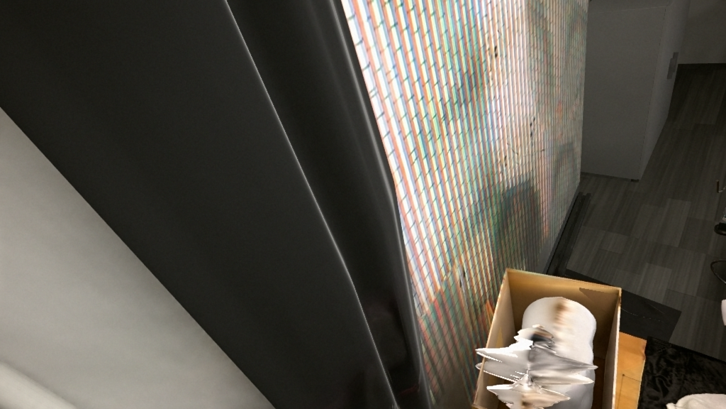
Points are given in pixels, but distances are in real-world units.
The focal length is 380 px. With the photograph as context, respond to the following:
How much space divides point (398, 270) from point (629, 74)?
8.009 ft

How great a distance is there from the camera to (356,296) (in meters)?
0.61

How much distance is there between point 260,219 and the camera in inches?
17.05

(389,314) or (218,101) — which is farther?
(389,314)

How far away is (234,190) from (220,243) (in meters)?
0.06

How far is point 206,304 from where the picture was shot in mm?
433

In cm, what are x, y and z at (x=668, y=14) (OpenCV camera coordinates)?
(166.5, -103.2, 207.7)

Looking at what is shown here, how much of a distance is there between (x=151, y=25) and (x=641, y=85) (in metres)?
2.86

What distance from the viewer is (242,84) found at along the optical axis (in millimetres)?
373

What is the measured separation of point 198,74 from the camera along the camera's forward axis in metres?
0.34

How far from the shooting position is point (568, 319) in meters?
0.90

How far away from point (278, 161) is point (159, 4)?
0.18 m

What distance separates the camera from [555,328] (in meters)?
0.88

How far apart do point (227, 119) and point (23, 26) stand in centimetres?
15.6

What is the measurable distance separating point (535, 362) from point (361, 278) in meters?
0.43

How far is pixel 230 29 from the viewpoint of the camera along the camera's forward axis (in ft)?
1.17

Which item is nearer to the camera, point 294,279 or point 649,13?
point 294,279

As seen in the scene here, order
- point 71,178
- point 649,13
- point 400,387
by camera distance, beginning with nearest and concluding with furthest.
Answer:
point 71,178 < point 400,387 < point 649,13

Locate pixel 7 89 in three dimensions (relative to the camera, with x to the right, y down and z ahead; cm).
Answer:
(-25.8, -8.3, 27.6)

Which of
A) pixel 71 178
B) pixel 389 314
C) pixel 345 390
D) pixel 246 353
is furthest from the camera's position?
pixel 389 314

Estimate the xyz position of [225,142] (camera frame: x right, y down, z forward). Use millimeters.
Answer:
(-137, -62, 379)

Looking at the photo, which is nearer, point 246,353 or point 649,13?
point 246,353

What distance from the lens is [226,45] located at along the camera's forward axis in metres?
0.35
